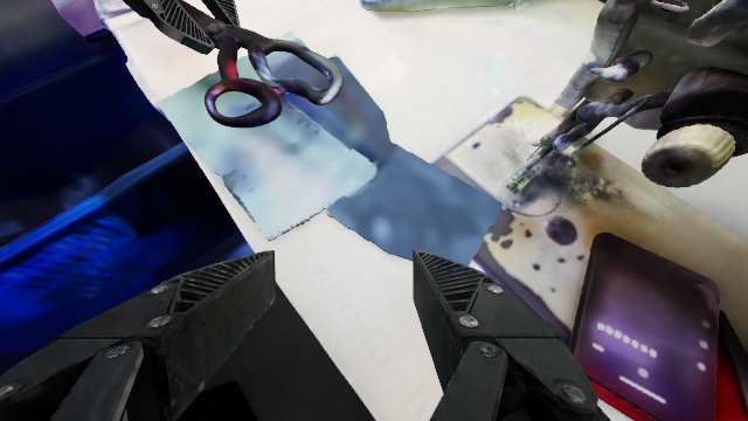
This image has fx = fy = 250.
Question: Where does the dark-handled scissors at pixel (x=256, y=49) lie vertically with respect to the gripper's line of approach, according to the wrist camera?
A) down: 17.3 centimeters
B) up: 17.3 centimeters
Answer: B

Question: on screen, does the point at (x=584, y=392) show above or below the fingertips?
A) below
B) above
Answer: A

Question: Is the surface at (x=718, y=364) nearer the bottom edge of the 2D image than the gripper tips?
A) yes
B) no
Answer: A

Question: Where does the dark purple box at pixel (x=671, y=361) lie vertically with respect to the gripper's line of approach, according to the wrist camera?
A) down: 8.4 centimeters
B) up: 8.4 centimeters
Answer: A

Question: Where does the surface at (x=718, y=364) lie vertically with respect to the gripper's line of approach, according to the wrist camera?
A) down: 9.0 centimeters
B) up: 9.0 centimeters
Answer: A

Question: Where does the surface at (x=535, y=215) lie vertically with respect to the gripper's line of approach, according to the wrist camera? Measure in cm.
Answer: up: 1.2 centimeters

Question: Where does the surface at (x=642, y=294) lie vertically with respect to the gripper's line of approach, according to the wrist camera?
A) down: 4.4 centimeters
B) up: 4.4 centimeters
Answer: A

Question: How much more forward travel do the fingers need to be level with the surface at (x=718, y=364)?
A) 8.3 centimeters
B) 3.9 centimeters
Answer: B

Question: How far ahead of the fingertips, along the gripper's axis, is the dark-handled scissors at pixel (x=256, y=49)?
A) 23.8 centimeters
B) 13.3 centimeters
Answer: B

